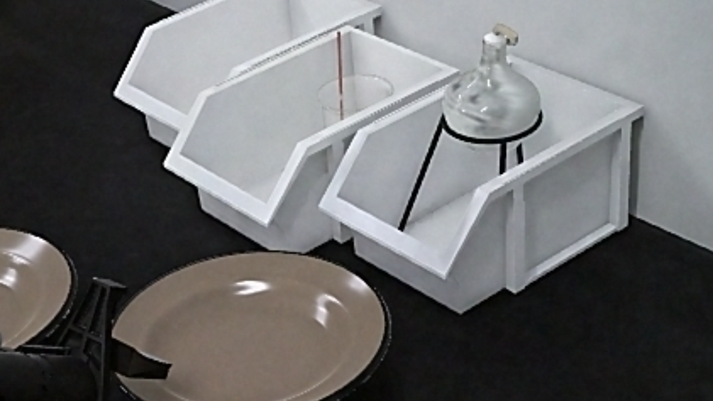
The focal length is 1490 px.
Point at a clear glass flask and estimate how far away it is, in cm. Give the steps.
Location: (478, 112)
Opposite edges: (471, 71), (536, 119)
Size in pixels = √((536 - 471)² + (119 - 71)²) = 81 px
Actual size ≈ 6.9 cm
Distance = focal length · actual size / size in pixels = 1490 · 6.9 / 81 = 126.9 cm
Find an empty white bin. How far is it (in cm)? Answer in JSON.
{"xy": [188, 60], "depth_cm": 157.7}
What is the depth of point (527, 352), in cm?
120.7
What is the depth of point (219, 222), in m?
1.432
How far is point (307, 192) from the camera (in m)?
1.334
